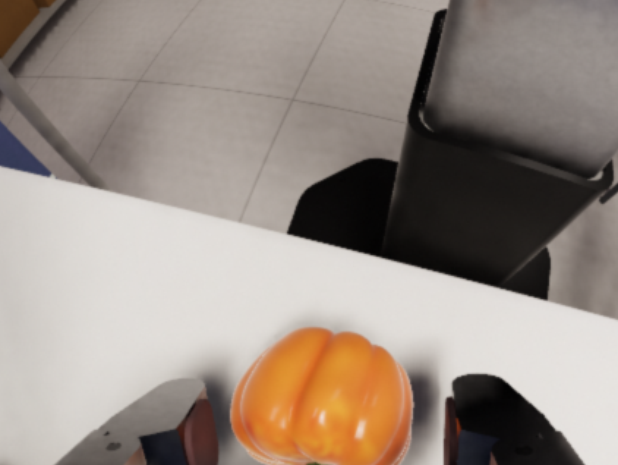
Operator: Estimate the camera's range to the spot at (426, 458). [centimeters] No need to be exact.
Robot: 20
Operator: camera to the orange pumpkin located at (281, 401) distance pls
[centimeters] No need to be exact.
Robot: 14
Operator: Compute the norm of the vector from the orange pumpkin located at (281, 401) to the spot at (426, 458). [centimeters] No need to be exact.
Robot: 11
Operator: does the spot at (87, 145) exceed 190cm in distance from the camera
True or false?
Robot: false
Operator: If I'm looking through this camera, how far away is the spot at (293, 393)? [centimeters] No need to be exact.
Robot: 15
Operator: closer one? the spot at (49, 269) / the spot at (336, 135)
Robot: spot at (49, 269)
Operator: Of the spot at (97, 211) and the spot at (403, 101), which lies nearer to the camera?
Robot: spot at (97, 211)
